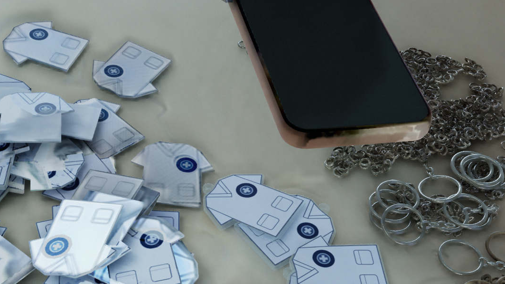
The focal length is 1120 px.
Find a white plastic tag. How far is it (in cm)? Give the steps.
Position in the image: (229, 203)
Endpoints: (205, 194), (297, 214)
Size in pixels = √((297 - 205)² + (214 - 194)²) = 94 px
True size ≈ 5.4 cm
Distance = focal length · true size / size in pixels = 1120 · 5.4 / 94 = 64.3 cm
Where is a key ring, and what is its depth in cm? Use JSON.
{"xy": [427, 204], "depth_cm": 65.2}
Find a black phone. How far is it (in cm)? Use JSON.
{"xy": [318, 34], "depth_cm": 55.0}
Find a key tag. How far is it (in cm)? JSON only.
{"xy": [160, 170], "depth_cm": 65.3}
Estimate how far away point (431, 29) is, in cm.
79.7
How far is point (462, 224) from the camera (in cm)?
64.3
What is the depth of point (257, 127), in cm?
69.7
